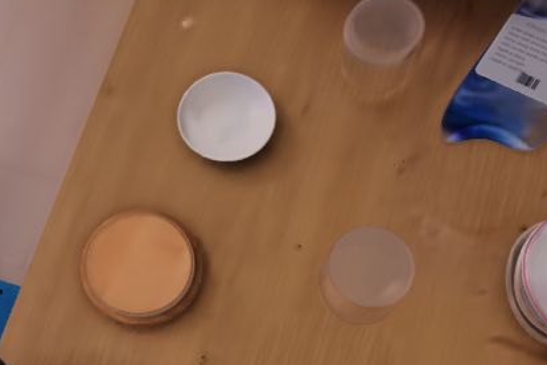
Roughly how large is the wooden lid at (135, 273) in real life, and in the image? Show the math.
Actual size ≈ 10.4 cm
Opposite edges: (100, 309), (184, 224)
Size in pixels = √((184 − 100)² + (309 − 224)²) = 120 px
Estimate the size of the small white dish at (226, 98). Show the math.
Actual size ≈ 8.8 cm
Opposite edges: (177, 116), (276, 116)
Size in pixels = 276 − 177 = 99 px
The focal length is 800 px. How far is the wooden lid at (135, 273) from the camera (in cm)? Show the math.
Distance = focal length × actual size / size in pixels = 800 × 10.4 / 120 = 69.3 cm
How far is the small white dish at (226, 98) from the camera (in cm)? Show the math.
Distance = focal length × actual size / size in pixels = 800 × 8.8 / 99 = 71.1 cm
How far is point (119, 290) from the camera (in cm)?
67.6
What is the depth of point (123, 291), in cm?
67.6
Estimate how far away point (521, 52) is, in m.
0.695
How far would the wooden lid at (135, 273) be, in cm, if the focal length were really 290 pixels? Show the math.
Distance = focal length × actual size / size in pixels = 290 × 10.4 / 120 = 25.1 cm
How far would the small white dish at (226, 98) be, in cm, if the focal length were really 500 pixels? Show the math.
Distance = focal length × actual size / size in pixels = 500 × 8.8 / 99 = 44.4 cm
